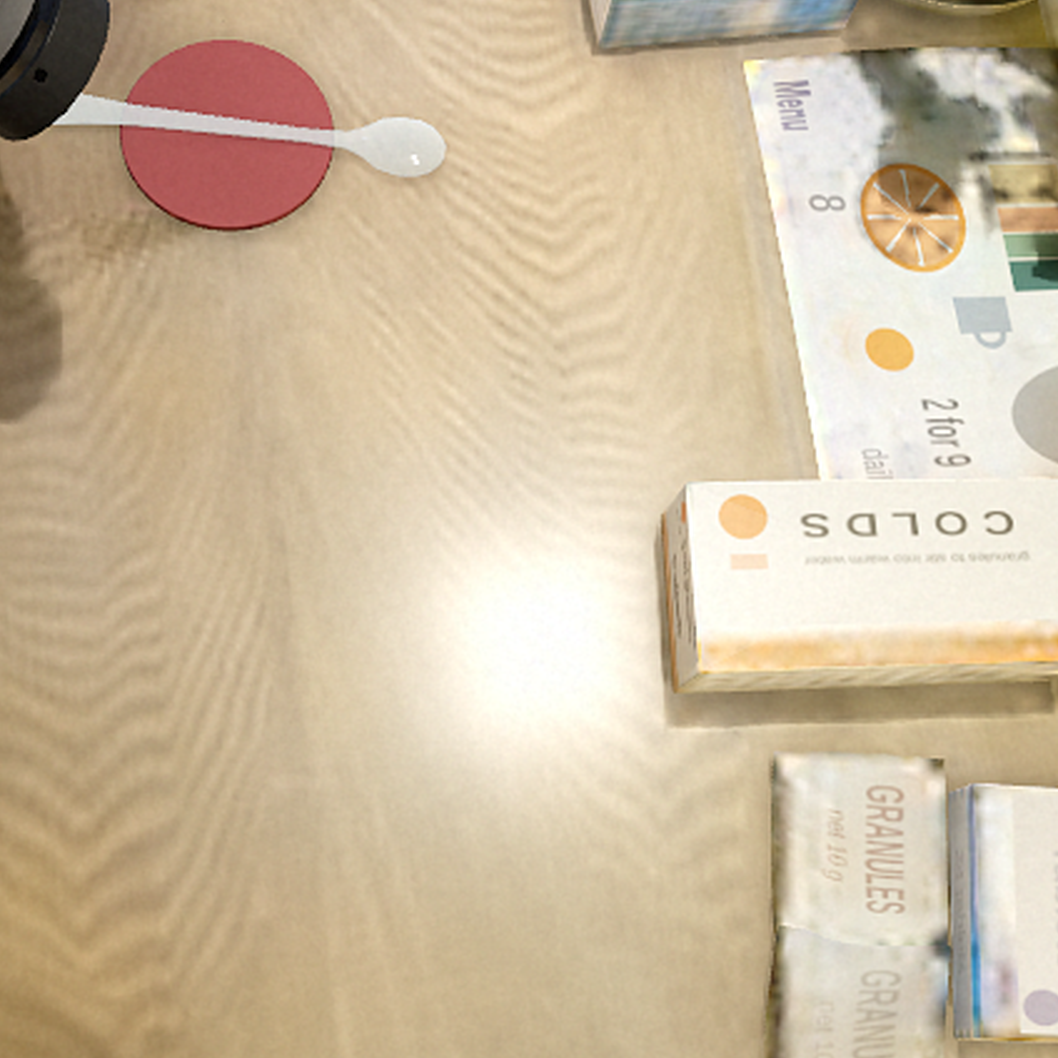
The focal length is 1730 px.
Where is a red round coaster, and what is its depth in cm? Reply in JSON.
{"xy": [228, 183], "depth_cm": 72.3}
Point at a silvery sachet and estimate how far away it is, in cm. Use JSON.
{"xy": [849, 849], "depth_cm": 68.5}
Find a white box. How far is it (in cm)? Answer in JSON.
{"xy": [991, 600], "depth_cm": 67.2}
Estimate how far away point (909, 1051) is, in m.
0.67
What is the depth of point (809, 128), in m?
0.77
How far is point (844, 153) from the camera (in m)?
0.77
